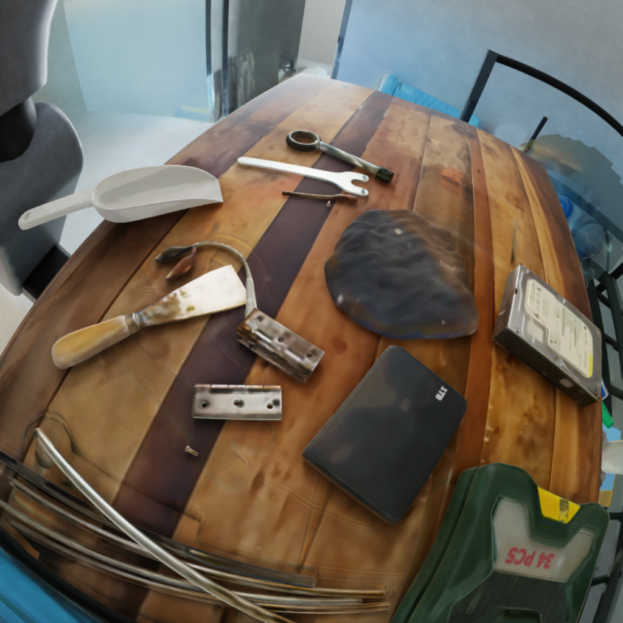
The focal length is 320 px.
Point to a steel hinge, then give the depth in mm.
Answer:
[221, 396], 212 mm

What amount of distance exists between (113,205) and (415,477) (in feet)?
1.266

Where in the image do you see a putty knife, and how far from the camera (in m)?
(229, 288), 0.264 m

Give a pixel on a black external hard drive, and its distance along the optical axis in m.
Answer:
(379, 468), 0.189 m

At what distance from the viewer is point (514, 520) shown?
0.157 meters

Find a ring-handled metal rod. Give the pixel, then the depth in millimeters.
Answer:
[371,168], 376 millimeters

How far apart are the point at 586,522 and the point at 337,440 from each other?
0.234 m

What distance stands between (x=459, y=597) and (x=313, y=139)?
1.683 ft

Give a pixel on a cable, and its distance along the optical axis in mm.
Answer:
(165, 256), 265 mm

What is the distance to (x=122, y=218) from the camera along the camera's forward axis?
269 millimetres

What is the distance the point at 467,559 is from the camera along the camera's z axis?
0.456ft

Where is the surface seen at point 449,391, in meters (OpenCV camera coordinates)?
(0.107, 0.062, 0.225)

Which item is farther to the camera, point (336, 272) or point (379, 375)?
point (336, 272)

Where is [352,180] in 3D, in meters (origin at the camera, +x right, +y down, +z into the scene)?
(0.051, -0.162, 0.370)

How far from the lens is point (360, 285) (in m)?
0.261

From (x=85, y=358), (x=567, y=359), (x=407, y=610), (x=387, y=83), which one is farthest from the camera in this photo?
(x=387, y=83)

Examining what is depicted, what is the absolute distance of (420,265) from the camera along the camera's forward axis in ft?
0.890

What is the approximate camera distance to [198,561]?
150 mm

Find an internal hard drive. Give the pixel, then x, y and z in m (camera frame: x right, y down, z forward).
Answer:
(530, 331), at (0.208, 0.019, 0.252)

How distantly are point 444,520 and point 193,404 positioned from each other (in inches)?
7.89

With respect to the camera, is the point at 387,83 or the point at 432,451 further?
the point at 387,83

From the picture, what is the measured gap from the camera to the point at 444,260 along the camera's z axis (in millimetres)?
282

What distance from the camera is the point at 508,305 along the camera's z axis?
0.276 metres
